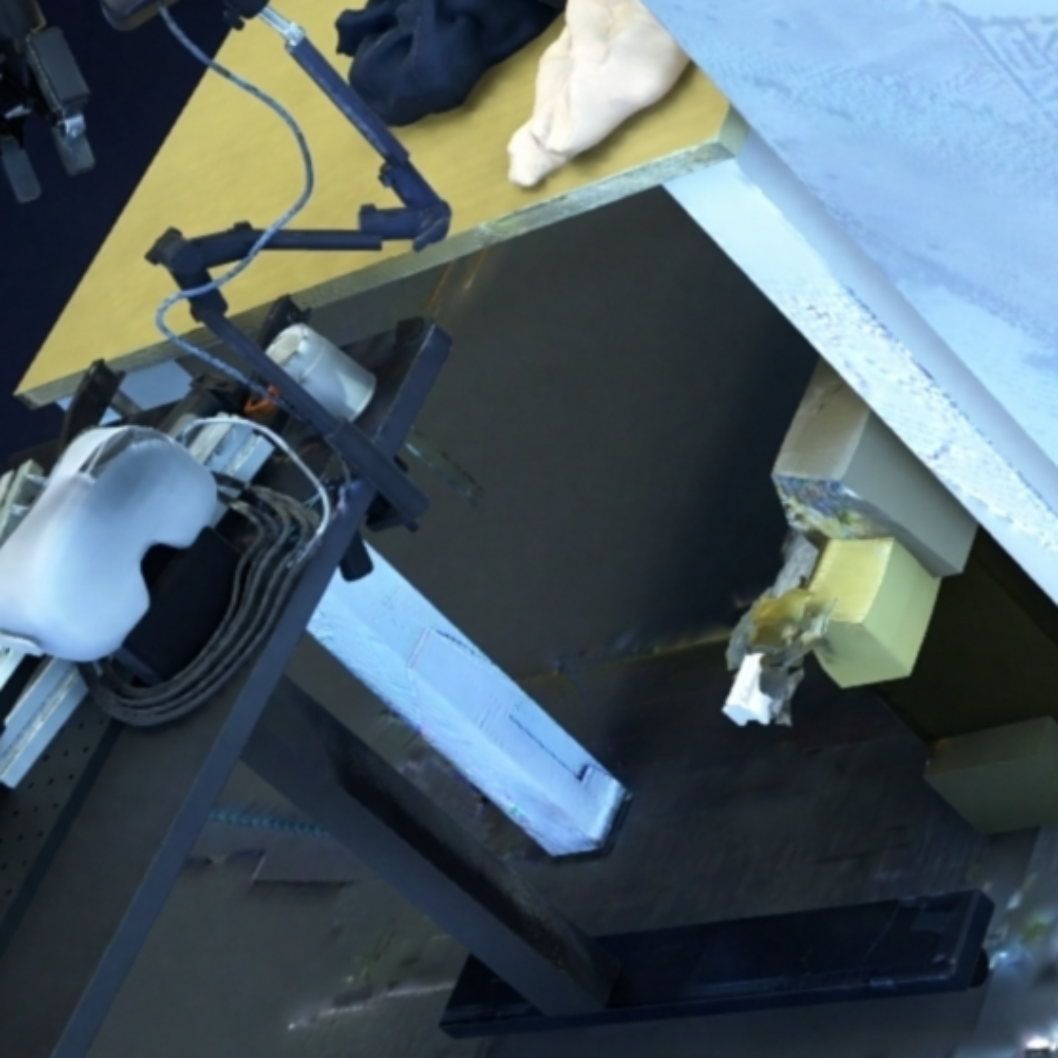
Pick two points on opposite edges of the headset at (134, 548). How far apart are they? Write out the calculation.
Physical size ≈ 17.5 cm
Endpoints: (59, 656), (197, 459)
Size in pixels = √((197 − 59)² + (656 − 459)²) = 241 px
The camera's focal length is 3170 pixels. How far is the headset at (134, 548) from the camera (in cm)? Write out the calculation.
Depth = focal length × physical size ÷ size in pixels = 3170 × 17.5 ÷ 241 = 230.2 cm
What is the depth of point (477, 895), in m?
2.876
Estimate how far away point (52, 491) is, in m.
2.290
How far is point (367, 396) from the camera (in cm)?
243.1
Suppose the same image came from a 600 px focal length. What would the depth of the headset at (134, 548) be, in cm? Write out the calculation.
Depth = focal length × physical size ÷ size in pixels = 600 × 17.5 ÷ 241 = 43.6 cm
